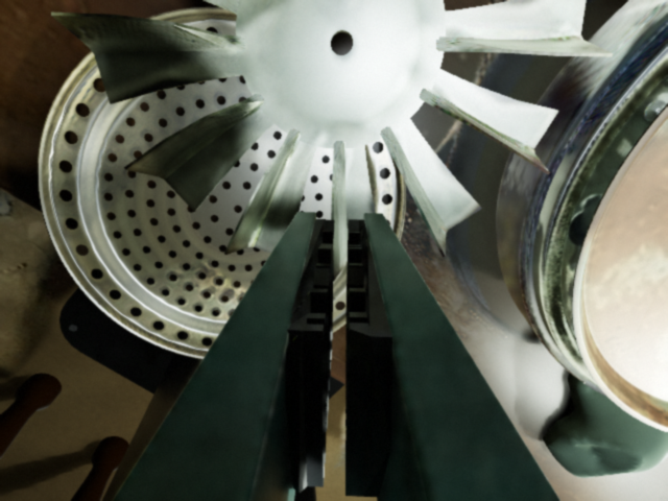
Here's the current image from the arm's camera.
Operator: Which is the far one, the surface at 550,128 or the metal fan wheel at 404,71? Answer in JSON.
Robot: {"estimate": "surface at 550,128"}
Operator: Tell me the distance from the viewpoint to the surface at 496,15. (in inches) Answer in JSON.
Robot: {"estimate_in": 2.8}
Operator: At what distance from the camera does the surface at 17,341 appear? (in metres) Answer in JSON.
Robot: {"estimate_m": 0.964}
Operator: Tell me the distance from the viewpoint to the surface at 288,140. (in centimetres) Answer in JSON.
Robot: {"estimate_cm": 7.8}
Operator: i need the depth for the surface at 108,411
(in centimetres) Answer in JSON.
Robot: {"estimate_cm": 107.1}
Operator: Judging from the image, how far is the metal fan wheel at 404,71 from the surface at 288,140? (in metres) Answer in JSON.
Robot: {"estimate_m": 0.028}
